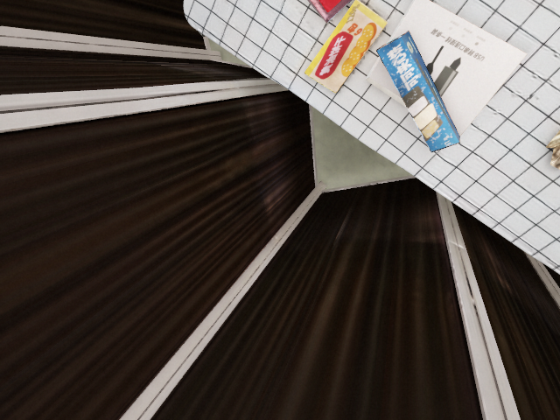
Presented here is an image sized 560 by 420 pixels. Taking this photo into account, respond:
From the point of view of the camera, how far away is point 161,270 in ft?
1.794

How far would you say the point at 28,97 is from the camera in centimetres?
35.1

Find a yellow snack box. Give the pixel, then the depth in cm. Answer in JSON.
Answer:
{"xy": [349, 30], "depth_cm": 59.0}

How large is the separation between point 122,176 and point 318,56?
442mm

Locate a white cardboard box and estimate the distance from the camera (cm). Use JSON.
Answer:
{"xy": [444, 43], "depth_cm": 52.4}

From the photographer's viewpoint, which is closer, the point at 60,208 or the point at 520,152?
the point at 60,208

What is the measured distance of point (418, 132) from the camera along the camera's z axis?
0.631m

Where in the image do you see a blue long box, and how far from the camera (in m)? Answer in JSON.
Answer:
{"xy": [404, 73], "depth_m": 0.521}

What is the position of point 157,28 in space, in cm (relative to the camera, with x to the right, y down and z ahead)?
(-44.7, -66.5, 112.8)

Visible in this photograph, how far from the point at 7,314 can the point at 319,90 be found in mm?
633

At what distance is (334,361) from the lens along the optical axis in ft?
1.654

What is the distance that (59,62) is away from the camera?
2.022ft

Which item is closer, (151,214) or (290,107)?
(151,214)

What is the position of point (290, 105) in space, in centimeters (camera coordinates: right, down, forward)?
(4.0, -38.0, 111.7)

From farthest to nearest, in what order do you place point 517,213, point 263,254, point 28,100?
point 263,254 > point 517,213 > point 28,100

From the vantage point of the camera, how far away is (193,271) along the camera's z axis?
63.3 cm

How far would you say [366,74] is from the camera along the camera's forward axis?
62.6cm

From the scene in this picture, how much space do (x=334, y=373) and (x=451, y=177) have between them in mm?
451

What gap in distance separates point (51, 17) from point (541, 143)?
115.4cm

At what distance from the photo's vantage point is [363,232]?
3.037 feet
